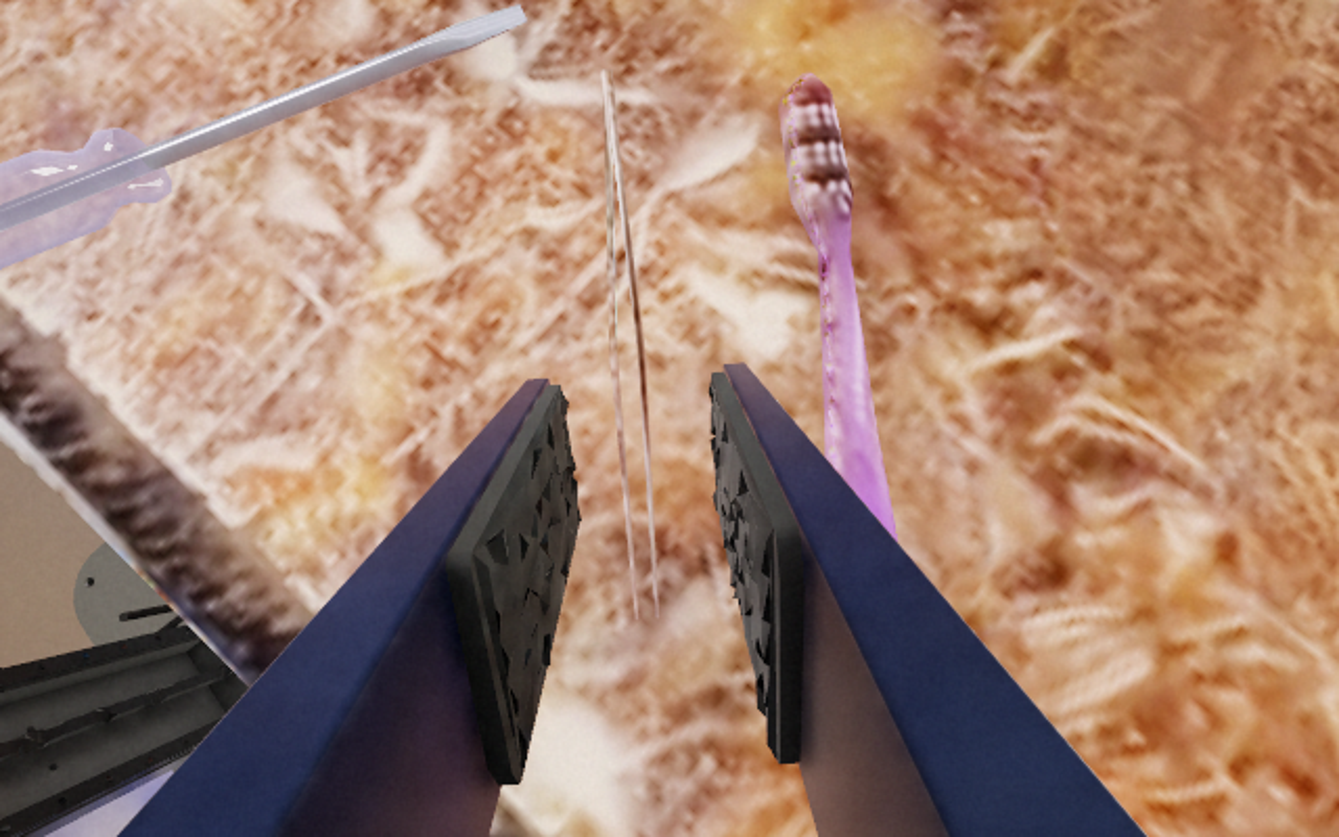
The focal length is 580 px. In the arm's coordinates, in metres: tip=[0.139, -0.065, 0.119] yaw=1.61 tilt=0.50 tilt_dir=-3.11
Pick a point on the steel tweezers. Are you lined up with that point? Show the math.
Steel tweezers: at (607, 76)
Where the gripper would land: (648, 460)
Offset right in the image ≈ -0.003 m
Offset up in the image ≈ 0.089 m
Image right, in the arm's axes = (cos(yaw), sin(yaw)) = (cos(1.61), sin(1.61)) = (-0.039, 0.999)
Image up, in the arm's axes = (-sin(yaw), cos(yaw)) = (-0.999, -0.039)
Move = offset right · image right + offset up · image up = -0.003 · (-0.039, 0.999) + 0.089 · (-0.999, -0.039) = (-0.089, -0.006) m
Target = tip + move = (0.139, -0.065) + (-0.089, -0.006) = (0.050, -0.071) m
Distance to move = √((-0.089)² + (-0.006)²) = 0.089 m
Lined up (within 0.02 m)? 0.089 ≥ 0.02, so no
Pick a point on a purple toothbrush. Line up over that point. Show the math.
Purple toothbrush: at (844, 388)
Where the gripper would land: (648, 460)
Offset right in the image ≈ 0.039 m
Offset up in the image ≈ 0.010 m
Image right, in the arm's axes = (cos(yaw), sin(yaw)) = (cos(1.61), sin(1.61)) = (-0.039, 0.999)
Image up, in the arm's axes = (-sin(yaw), cos(yaw)) = (-0.999, -0.039)
Move = offset right · image right + offset up · image up = 0.039 · (-0.039, 0.999) + 0.010 · (-0.999, -0.039) = (-0.012, 0.039) m
Target = tip + move = (0.139, -0.065) + (-0.012, 0.039) = (0.127, -0.026) m
Distance to move = √((-0.012)² + 0.039²) = 0.041 m
Lined up before the move (within 0.02 m)? 0.041 ≥ 0.02, so no
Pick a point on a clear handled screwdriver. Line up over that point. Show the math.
Clear handled screwdriver: at (70, 193)
Where the gripper would land: (648, 460)
Offset right in the image ≈ -0.114 m
Offset up in the image ≈ 0.064 m
Image right, in the arm's axes = (cos(yaw), sin(yaw)) = (cos(1.61), sin(1.61)) = (-0.039, 0.999)
Image up, in the arm's axes = (-sin(yaw), cos(yaw)) = (-0.999, -0.039)
Move = offset right · image right + offset up · image up = -0.114 · (-0.039, 0.999) + 0.064 · (-0.999, -0.039) = (-0.059, -0.116) m
Target = tip + move = (0.139, -0.065) + (-0.059, -0.116) = (0.080, -0.181) m
Distance to move = √((-0.059)² + (-0.116)²) = 0.130 m
Lined up before the move (within 0.02 m)? 0.130 ≥ 0.02, so no
